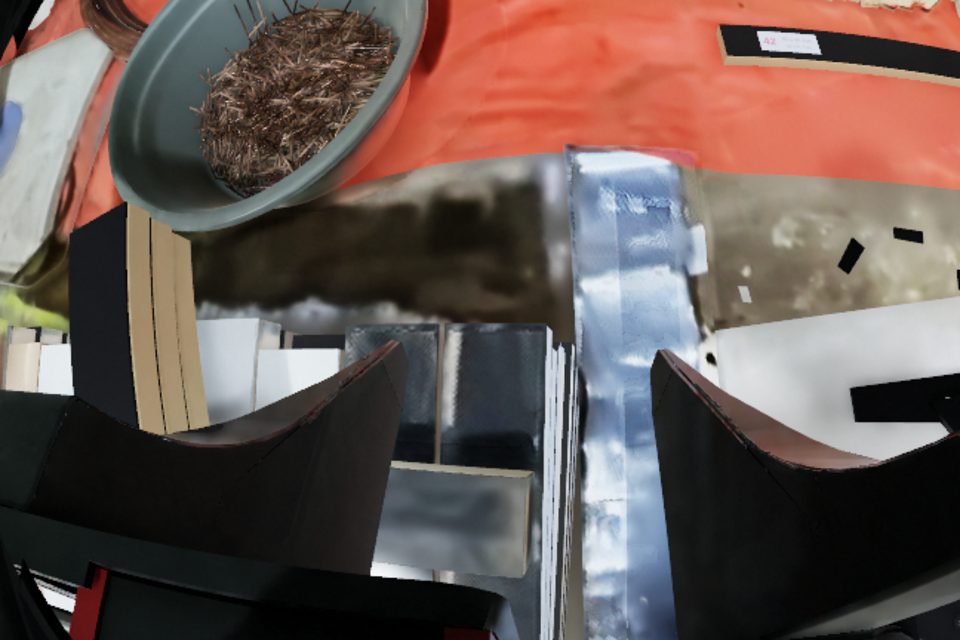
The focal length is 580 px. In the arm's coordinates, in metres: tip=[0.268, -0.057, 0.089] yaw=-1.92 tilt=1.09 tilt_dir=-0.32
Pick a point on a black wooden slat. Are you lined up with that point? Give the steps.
Black wooden slat: at (113, 359)
Going straight down, the gripper lands at: (551, 377)
Offset right in the picture: about -0.166 m
Offset up in the picture: about -0.005 m (measured parallel to the ground, though from here the point appears above the landing spot)
Picture right, in the arm's axes = (cos(yaw), sin(yaw)) = (cos(-1.92), sin(-1.92)) = (-0.342, -0.940)
Picture up, in the arm's axes = (-sin(yaw), cos(yaw)) = (0.940, -0.342)
Move = offset right * picture right + offset up * picture up = -0.166 * (-0.342, -0.940) + (-0.005) * (0.940, -0.342) = (0.052, 0.158) m
Goal = tip + move = (0.268, -0.057) + (0.052, 0.158) = (0.320, 0.101) m
Length of the move = sqrt(0.052^2 + 0.158^2) = 0.166 m
Lined up (within 0.02 m)? 0.166 >= 0.02, so no
